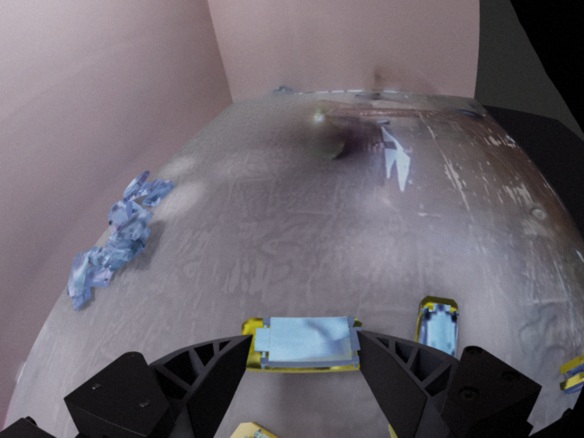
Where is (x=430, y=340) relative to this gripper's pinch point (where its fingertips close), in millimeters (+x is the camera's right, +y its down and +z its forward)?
(77, 9, 5)

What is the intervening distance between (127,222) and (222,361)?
21.2cm

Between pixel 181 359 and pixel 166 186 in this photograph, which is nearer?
pixel 181 359

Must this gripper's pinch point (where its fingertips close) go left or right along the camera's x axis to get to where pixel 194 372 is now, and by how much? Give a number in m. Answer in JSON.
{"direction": "left", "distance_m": 0.042}

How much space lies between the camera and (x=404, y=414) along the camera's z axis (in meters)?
0.059

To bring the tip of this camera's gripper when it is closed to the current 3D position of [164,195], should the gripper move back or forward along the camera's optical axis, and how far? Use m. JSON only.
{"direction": "forward", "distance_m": 0.189}

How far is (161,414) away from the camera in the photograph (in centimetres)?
3.7

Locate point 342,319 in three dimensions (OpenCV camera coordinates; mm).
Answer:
(25, 50, 117)

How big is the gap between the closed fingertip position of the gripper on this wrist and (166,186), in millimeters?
283

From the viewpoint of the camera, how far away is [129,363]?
0.054m

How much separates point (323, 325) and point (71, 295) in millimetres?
249

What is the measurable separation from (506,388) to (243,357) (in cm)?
10.1

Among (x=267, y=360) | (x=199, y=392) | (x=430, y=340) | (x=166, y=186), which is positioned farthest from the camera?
(x=166, y=186)

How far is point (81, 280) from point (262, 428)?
221 mm

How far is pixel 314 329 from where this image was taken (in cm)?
11.2

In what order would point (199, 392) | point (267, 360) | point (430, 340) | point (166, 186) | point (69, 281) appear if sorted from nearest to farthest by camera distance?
point (199, 392)
point (267, 360)
point (430, 340)
point (69, 281)
point (166, 186)

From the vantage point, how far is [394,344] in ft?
0.291

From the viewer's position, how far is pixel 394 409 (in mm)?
65

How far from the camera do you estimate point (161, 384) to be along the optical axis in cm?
6.3

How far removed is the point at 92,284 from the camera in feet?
0.679

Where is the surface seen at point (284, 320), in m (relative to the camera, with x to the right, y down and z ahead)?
(-0.003, 0.050, 0.116)

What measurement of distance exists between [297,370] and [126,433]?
3.41 inches

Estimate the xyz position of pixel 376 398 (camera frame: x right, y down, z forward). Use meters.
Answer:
(0.035, 0.073, 0.081)

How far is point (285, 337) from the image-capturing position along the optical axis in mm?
109

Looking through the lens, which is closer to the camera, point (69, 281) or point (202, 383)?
point (202, 383)

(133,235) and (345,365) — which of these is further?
(133,235)

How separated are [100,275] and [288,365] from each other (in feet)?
0.750
